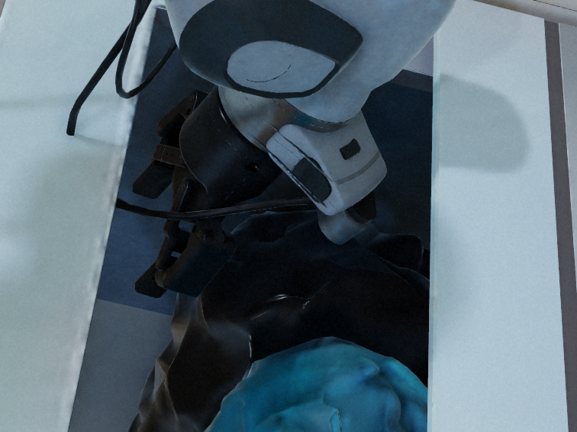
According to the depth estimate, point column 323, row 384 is 103.5 centimeters from the camera.
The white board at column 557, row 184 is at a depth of 107.4 centimeters.
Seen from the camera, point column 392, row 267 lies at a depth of 121.5 centimeters.
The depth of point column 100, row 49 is 109.3 centimeters.
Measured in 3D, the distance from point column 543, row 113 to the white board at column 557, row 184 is 6.7 centimeters.
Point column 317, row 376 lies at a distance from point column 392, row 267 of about 19.5 centimeters.
